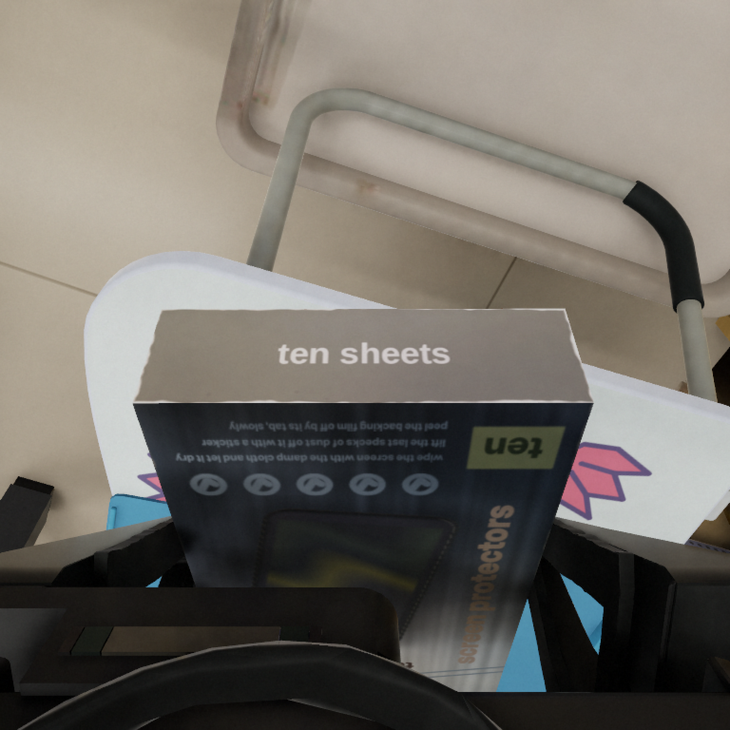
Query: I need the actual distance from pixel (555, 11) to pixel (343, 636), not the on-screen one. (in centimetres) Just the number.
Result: 47.7
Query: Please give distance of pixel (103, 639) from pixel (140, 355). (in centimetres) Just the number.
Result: 25.1
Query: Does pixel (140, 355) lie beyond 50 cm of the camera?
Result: Nope
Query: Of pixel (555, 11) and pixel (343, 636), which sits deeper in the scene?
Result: pixel (555, 11)
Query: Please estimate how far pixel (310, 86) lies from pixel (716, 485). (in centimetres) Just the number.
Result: 36.1
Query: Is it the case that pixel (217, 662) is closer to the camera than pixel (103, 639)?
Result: Yep
